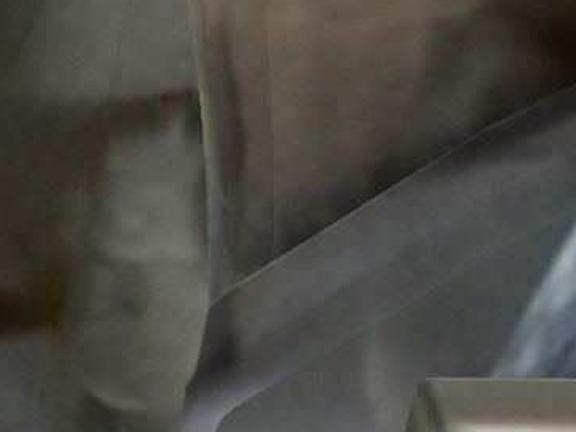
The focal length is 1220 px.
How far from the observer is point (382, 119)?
40.4 centimetres

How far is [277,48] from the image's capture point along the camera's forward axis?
1.258 ft

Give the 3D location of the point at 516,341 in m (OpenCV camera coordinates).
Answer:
(0.069, 0.038, 0.361)

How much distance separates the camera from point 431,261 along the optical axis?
1.152 feet

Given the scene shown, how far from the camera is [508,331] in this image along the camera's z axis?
1.179ft

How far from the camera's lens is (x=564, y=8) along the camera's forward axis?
37.8 cm

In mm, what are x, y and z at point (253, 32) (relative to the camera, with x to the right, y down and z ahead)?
(-10, -57, 380)

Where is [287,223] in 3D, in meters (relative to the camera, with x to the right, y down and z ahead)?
(0.000, 0.003, 0.427)

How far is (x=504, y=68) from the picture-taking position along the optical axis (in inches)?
15.49

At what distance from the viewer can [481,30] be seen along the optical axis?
1.260ft

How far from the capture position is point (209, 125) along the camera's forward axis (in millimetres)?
422

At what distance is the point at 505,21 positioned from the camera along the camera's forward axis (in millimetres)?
382
